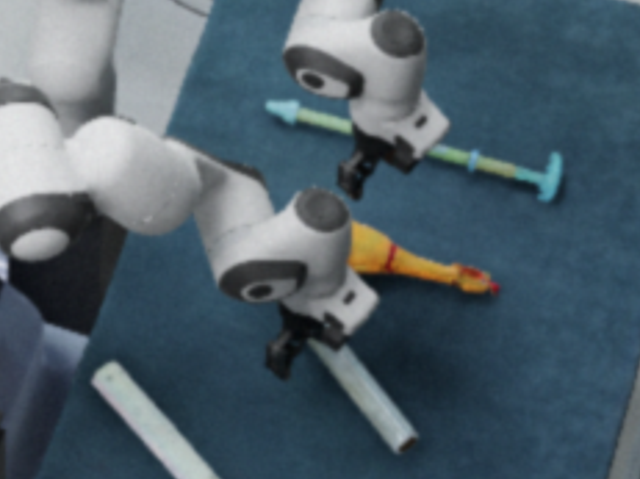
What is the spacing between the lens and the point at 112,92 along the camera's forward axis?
4561mm

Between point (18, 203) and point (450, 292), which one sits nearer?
point (18, 203)

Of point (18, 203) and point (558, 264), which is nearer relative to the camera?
point (18, 203)

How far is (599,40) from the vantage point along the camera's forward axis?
492.6 centimetres

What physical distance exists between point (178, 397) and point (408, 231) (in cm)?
41.8

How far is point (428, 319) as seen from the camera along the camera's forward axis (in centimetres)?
465.0

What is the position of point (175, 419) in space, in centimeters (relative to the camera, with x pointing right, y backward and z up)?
(-19.1, -453.6, -23.9)

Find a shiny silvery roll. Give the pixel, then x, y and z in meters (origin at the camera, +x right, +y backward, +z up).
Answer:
[378, 416], at (0.077, -4.526, -0.235)

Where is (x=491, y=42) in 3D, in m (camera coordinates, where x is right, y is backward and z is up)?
(0.246, -4.909, 0.282)

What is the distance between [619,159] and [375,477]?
0.630m

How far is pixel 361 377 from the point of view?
454.9cm

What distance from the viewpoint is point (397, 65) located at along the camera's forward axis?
4.263m

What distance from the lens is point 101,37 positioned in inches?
172.89

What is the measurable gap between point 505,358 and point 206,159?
0.648 meters

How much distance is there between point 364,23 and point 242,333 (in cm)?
54.5

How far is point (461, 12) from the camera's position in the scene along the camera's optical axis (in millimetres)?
4933

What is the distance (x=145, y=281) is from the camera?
15.247 ft

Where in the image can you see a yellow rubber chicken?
[367, 250]

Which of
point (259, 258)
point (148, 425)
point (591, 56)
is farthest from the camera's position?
point (591, 56)
